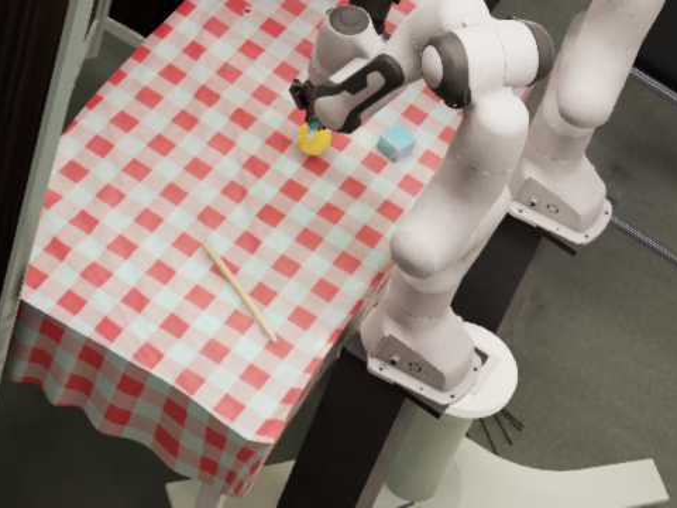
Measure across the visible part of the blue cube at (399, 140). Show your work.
Physical size ≈ 6.4 cm
Opposite edges: (385, 155), (408, 131)
Apparent size = sqrt((408 - 385)^2 + (155 - 131)^2) = 33 px
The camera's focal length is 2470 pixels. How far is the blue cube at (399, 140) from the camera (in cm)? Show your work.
Depth = focal length * physical size / apparent size = 2470 * 6.4 / 33 = 479.0 cm
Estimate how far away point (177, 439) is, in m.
4.227
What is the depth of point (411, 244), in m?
3.991
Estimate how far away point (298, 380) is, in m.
4.232
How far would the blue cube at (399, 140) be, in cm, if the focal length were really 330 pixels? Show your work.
Depth = focal length * physical size / apparent size = 330 * 6.4 / 33 = 64.0 cm
